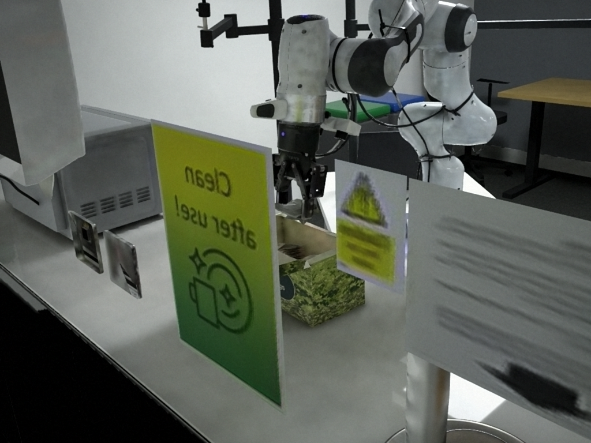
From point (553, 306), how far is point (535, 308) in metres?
0.013

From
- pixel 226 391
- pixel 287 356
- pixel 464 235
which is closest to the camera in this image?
pixel 464 235

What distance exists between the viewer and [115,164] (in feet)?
4.934

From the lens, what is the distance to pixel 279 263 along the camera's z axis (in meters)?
1.063

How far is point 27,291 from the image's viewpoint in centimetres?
128.1

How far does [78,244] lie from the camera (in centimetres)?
100.8

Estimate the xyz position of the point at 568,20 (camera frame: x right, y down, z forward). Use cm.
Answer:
(76.5, -56.3, 171.8)

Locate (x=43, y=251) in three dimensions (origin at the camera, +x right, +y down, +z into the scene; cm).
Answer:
(-60.3, 7.2, 146.8)

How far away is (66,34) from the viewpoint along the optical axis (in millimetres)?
1088

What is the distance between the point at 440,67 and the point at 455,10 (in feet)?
0.608

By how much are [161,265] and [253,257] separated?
2.575 feet

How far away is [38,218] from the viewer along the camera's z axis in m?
1.539

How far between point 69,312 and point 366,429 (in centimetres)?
64.4

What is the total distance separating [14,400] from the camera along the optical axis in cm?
172.2

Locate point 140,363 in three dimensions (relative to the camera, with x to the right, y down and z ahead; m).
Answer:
(-0.256, 0.235, 1.014)

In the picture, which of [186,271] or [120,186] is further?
[120,186]

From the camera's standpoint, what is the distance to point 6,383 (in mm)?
1738

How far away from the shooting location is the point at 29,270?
4.509ft

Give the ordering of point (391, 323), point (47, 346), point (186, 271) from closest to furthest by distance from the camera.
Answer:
point (186, 271) < point (391, 323) < point (47, 346)

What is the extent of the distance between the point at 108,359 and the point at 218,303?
41.9cm

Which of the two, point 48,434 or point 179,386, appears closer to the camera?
point 179,386

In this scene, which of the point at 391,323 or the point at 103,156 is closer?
the point at 391,323

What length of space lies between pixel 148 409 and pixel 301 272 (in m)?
0.337
